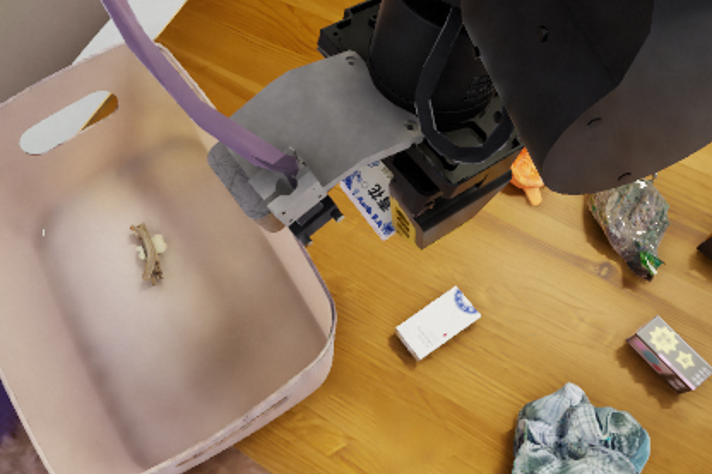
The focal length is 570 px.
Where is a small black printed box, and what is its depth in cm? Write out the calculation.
Position in the image: (680, 379)
Endpoints: (654, 371), (684, 340)
Apparent size = √((684 - 654)² + (371 - 340)²) = 43 px
Actual size ≈ 2.9 cm
Depth = focal length × actual size / apparent size = 570 × 2.9 / 43 = 38.4 cm
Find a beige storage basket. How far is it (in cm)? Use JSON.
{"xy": [182, 363], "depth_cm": 44.1}
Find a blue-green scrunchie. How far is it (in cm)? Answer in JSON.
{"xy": [582, 468], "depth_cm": 35.0}
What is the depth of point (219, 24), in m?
0.554
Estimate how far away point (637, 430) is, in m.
0.350
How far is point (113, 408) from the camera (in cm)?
43.4
